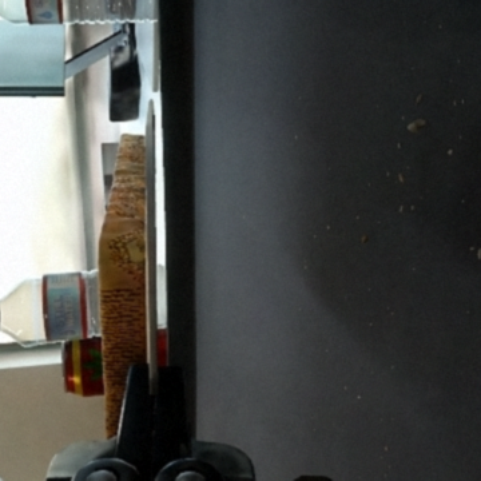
### Is the water bottle near (76, 318) left or right of the gripper, and by how much? (Unit: inches) Tell me briefly.
Probably 3.4 inches left.

### how far forward along the gripper's pointing direction is the water bottle near (76, 318) relative to the finger tips
(Unit: inches) Tell me briefly.
Estimated 14.1 inches.

